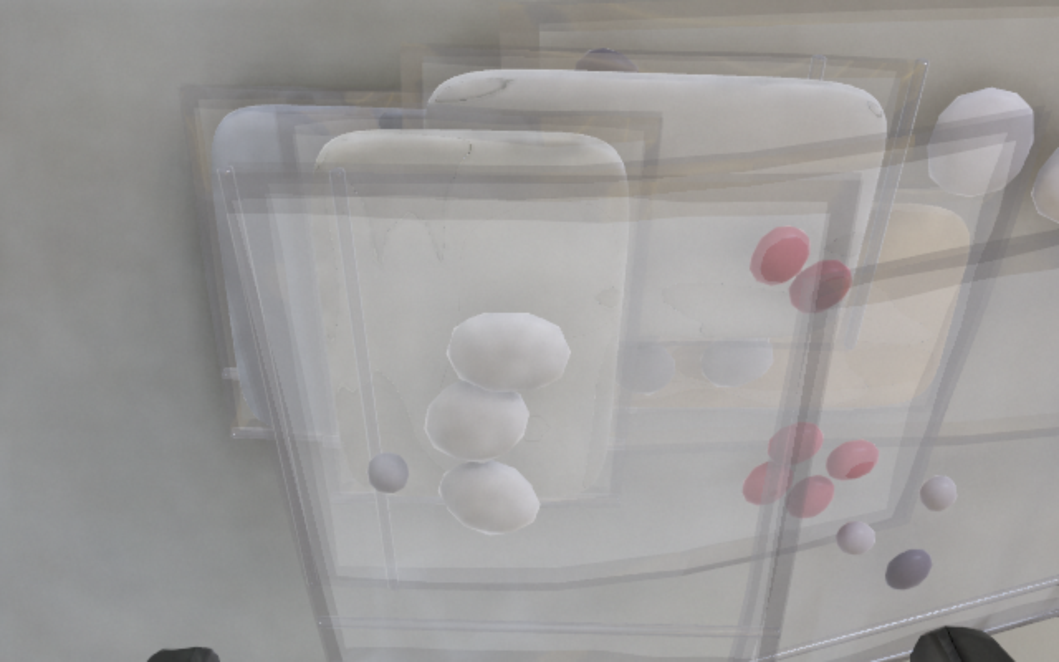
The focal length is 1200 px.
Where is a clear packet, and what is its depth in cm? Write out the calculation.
Location: (444, 474)
Edge pixels: (260, 417), (820, 417)
Size in pixels = 820 - 260 = 560 px
True size ≈ 4.4 cm
Distance from the camera = focal length * true size / size in pixels = 1200 * 4.4 / 560 = 9.4 cm
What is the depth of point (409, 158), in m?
0.088
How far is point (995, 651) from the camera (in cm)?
9.3
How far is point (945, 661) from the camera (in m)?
0.092
